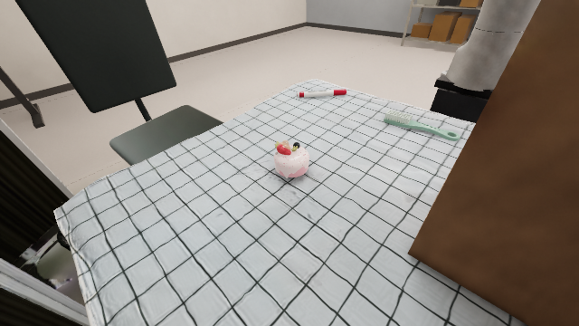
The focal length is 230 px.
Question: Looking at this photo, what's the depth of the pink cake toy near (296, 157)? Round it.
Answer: 16 in

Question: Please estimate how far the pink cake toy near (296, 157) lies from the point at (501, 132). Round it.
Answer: 11 in

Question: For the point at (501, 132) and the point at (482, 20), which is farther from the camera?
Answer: the point at (482, 20)

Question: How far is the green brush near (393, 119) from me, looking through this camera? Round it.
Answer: 21 in

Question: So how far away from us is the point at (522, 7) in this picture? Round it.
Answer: 20 in

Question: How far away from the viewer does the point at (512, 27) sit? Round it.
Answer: 21 in

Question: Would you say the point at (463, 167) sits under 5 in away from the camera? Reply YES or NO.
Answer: NO

